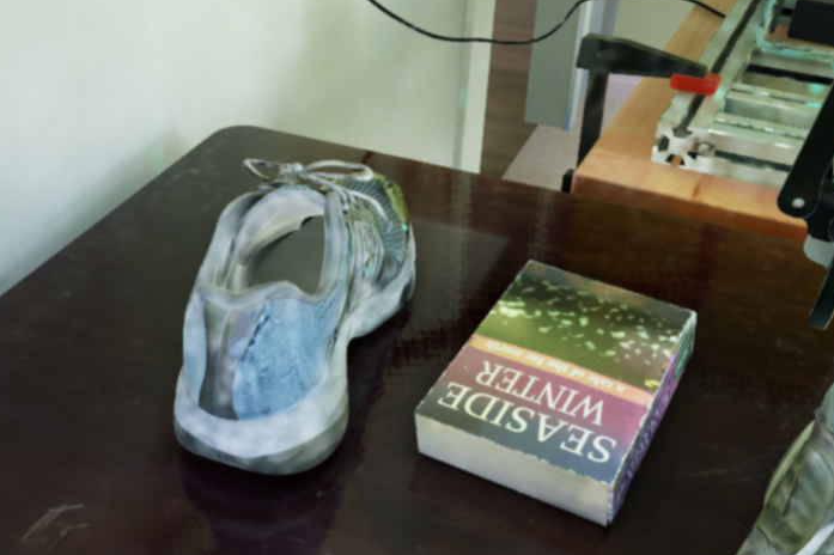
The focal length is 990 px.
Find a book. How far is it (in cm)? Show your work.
Pixel: (549, 386)
Edge pixels: (464, 345), (659, 423)
Size in pixels = sqrt((659 - 464)^2 + (423 - 345)^2) = 210 px
Physical size: about 11.4 cm
Depth = focal length * physical size / size in pixels = 990 * 11.4 / 210 = 53.7 cm
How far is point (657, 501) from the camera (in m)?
0.51
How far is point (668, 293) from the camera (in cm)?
66.0
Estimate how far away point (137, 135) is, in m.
0.84
